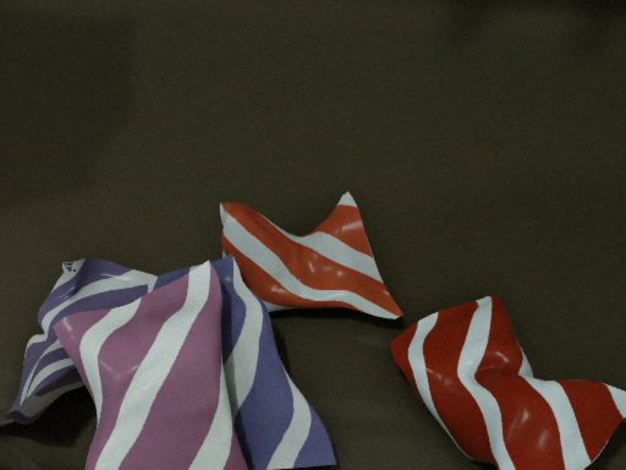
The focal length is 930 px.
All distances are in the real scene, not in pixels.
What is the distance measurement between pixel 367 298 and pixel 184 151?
5.98 inches

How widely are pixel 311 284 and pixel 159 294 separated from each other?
8.7 cm

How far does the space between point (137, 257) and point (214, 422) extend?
0.480 ft

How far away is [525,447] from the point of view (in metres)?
0.402

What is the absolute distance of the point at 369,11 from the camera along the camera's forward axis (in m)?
0.607

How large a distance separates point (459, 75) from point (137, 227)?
218mm

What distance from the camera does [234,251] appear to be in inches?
18.72

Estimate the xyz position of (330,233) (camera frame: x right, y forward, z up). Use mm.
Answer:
(9, 477, 1)

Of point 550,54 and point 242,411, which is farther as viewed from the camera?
point 550,54

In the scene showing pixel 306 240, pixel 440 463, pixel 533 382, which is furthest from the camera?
pixel 306 240

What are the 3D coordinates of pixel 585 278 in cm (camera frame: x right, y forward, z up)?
(14.6, 50.1, -2.3)

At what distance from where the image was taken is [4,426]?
46.1cm

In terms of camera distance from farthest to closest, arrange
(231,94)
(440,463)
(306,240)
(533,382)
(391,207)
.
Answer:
(231,94)
(391,207)
(306,240)
(440,463)
(533,382)

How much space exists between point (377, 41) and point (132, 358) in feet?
0.966

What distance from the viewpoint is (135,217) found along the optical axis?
20.67 inches

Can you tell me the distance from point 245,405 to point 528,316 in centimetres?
16.2

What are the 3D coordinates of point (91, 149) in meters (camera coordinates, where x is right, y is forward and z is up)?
(-0.131, 0.551, 0.050)

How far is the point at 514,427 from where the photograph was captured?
16.06 inches

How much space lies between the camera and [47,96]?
573 millimetres

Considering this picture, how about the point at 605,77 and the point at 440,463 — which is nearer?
the point at 440,463

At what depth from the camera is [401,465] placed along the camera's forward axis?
44.8cm

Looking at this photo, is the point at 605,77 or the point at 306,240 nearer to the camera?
the point at 306,240

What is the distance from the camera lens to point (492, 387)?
42.6 cm
